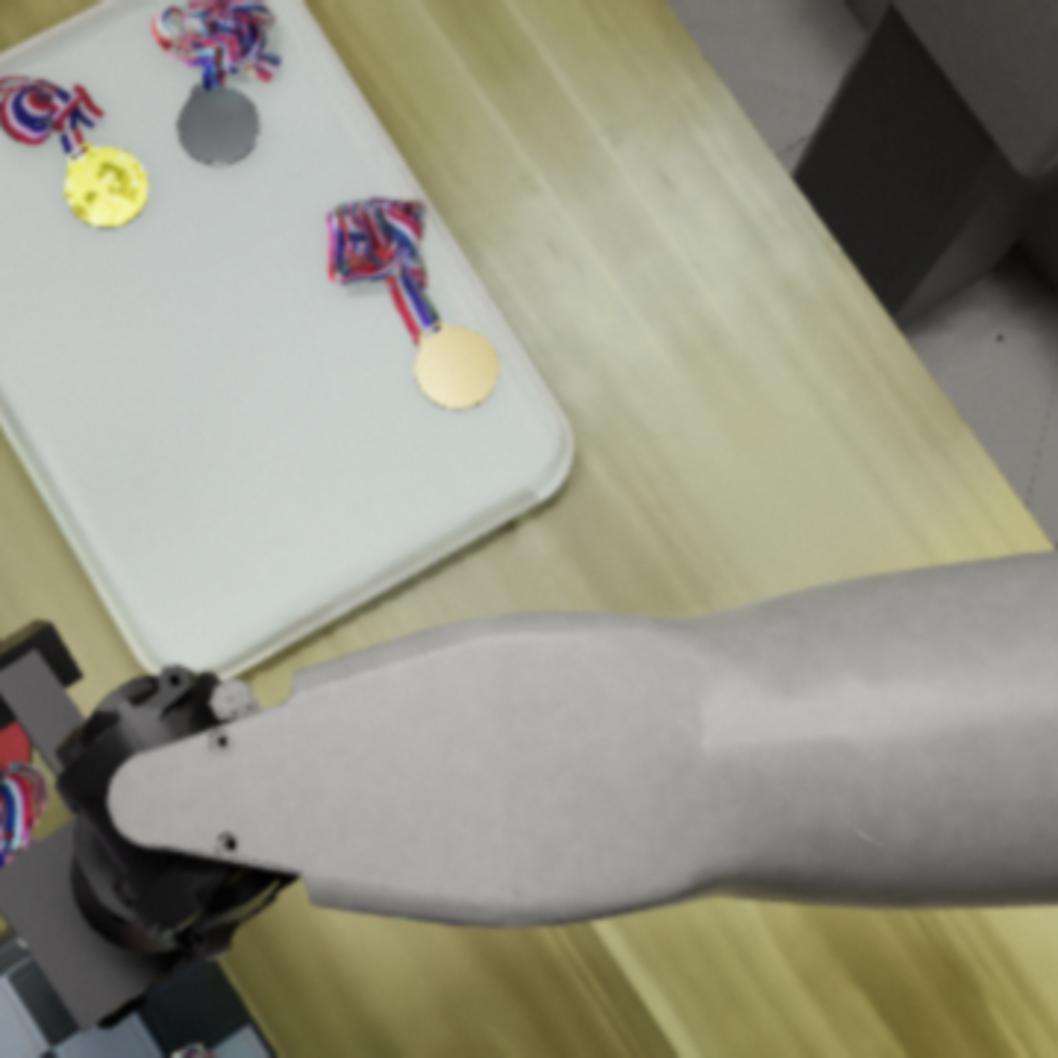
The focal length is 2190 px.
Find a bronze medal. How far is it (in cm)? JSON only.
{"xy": [448, 354], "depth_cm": 102.1}
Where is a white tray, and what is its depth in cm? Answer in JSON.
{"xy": [168, 421], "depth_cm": 101.3}
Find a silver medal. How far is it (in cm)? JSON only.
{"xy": [233, 116], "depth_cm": 104.5}
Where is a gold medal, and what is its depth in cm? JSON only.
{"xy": [95, 186], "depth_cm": 103.4}
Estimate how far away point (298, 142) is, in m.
1.048
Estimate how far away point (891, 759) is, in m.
0.615
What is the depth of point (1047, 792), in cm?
61.1
